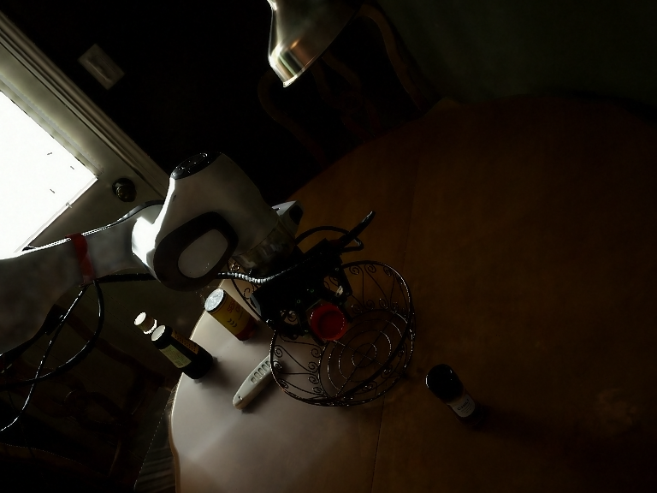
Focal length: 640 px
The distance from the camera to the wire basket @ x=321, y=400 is 1.08 m.
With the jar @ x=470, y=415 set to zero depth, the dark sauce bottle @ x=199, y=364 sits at 0.46 m.
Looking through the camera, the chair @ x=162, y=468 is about 1.81 m away.
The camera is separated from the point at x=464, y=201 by 1.38 m.
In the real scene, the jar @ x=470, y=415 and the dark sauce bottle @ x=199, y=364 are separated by 0.69 m, point to point.
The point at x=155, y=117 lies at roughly 2.02 m from the camera.
